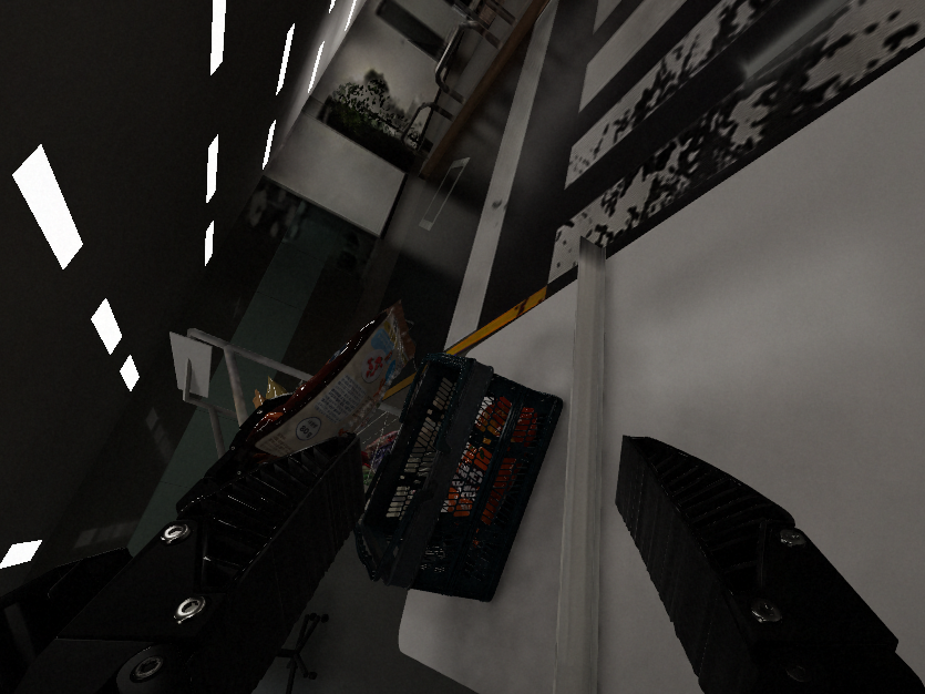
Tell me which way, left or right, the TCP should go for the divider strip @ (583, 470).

With the gripper as reference, the divider strip @ (583, 470) sits to the right.

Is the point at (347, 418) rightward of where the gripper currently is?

no

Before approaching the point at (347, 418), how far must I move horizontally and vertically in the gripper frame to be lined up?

The in-plane displacement from the gripper axis to the point at (347, 418) amounts to 0.149 meters to the left and 0.112 meters down.

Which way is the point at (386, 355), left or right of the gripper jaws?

Aligning the TCP with the point at (386, 355) requires a shift to the left.

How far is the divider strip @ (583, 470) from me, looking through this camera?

Measured from the camera, the divider strip @ (583, 470) is 0.540 meters away.

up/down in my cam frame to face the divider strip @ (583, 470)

Going by the hand-eye camera, the hand must shift toward the divider strip @ (583, 470) down.

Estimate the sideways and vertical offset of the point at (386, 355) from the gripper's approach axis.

In the gripper's own frame, pointing the fingers straight at the point at (386, 355) calls for a shift of 0.116 meters to the left and 0.059 meters down.

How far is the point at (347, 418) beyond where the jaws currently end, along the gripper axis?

In the pointing direction, the distance still to close between the jaws and the point at (347, 418) is 0.255 meters.

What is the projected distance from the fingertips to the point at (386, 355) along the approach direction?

Counting only the direction the gripper points, the point at (386, 355) is ahead of the jaw tips by 0.287 meters.

